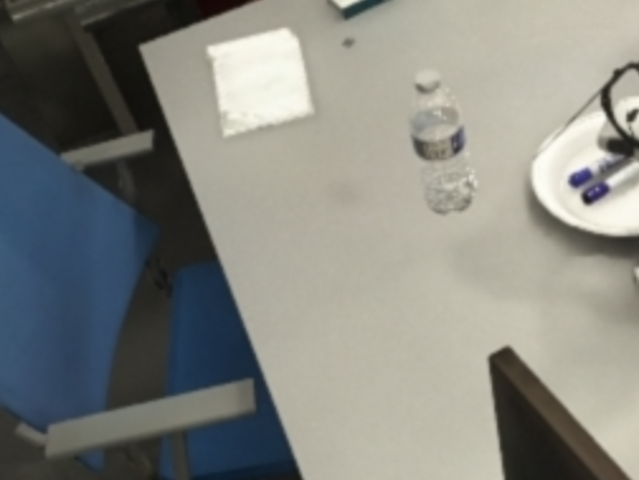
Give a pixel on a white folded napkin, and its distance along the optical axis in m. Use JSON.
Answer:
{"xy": [277, 77], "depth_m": 1.559}

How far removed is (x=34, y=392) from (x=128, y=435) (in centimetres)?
17.5

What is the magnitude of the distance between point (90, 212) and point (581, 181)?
0.755 metres

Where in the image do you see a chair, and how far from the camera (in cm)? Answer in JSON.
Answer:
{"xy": [62, 250], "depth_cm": 154.0}

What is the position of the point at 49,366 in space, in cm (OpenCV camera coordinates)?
(-36.1, 17.1, 141.8)

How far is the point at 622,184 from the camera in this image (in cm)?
124.4

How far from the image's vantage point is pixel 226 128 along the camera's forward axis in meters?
1.502

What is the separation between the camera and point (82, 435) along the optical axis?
1272 mm

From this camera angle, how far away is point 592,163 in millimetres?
1269

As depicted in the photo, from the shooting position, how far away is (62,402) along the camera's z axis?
4.618ft

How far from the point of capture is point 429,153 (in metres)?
1.215

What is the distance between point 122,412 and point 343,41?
2.147ft

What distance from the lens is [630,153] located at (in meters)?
1.022

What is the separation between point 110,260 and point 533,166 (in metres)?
0.687

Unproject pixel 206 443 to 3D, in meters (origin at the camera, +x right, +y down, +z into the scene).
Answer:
(-0.161, 0.291, 1.498)

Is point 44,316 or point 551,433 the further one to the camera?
point 44,316

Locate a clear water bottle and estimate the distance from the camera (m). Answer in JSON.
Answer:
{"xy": [437, 171], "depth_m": 1.235}

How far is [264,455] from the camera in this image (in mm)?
1463
